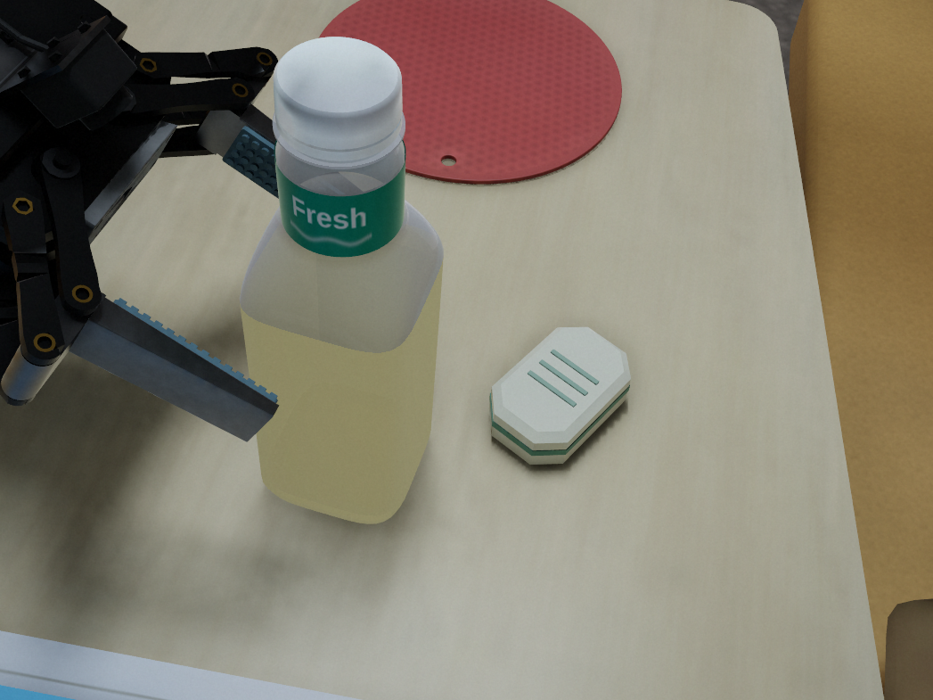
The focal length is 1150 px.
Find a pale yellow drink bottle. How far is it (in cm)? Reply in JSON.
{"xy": [379, 267], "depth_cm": 36.8}
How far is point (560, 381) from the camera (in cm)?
49.8
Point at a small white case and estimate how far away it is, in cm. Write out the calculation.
Position in the image: (547, 396)
Opposite edges: (506, 446), (609, 342)
Apparent size = √((609 − 506)² + (446 − 342)²) = 146 px
True size ≈ 6.6 cm
Depth = focal length × true size ÷ apparent size = 1150 × 6.6 ÷ 146 = 52.0 cm
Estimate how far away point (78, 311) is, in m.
0.35
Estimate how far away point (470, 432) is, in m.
0.50
